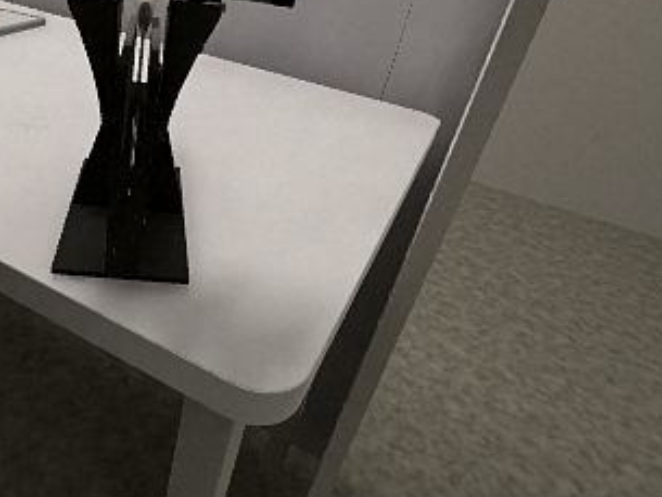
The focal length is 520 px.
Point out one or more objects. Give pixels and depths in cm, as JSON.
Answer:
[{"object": "black knife stand", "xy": [105, 207], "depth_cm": 33.4}]

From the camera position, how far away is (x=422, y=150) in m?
0.62

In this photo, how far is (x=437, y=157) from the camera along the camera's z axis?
813 millimetres

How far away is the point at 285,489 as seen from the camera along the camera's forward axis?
105.9 centimetres

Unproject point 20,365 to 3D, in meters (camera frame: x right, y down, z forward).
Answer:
(-0.701, 0.271, 1.061)

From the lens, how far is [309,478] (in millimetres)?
1099

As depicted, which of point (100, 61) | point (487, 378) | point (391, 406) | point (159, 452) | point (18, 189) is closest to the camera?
point (100, 61)

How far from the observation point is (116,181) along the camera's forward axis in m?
0.25

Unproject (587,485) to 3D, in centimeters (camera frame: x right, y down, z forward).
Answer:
(50.8, 50.0, 134.3)

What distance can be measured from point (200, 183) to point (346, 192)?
0.423 feet

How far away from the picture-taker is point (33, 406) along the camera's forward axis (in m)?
0.99

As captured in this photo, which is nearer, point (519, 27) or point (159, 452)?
point (519, 27)

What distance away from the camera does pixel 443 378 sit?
1494mm

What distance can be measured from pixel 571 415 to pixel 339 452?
113.9 cm

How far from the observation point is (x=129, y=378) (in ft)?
3.74

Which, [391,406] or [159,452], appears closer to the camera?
[159,452]

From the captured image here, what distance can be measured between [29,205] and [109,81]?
13.9cm

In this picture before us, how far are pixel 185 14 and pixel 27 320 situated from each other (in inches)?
47.76
